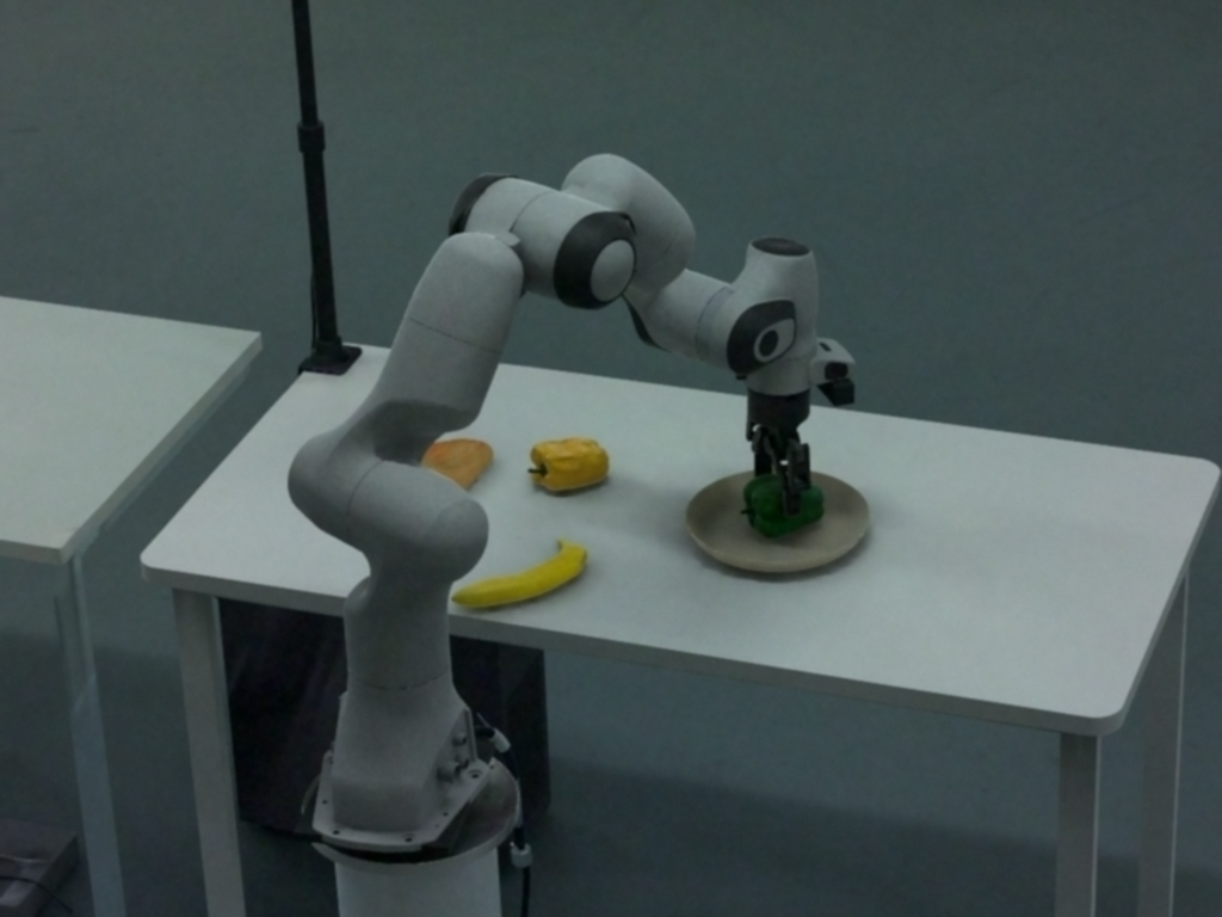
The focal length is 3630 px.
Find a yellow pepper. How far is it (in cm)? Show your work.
Location: (580, 456)
Edges: (528, 469), (608, 457)
Size in pixels = sqrt((608 - 528)^2 + (469 - 457)^2) = 81 px
Physical size ≈ 9.9 cm
Distance from the camera = focal length * physical size / size in pixels = 3630 * 9.9 / 81 = 443.7 cm
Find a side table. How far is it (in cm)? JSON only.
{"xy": [128, 401], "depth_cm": 482.6}
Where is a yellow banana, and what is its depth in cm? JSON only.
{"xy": [568, 568], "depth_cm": 426.5}
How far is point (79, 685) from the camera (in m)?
4.64
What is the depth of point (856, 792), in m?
5.29
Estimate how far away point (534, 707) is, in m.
5.13
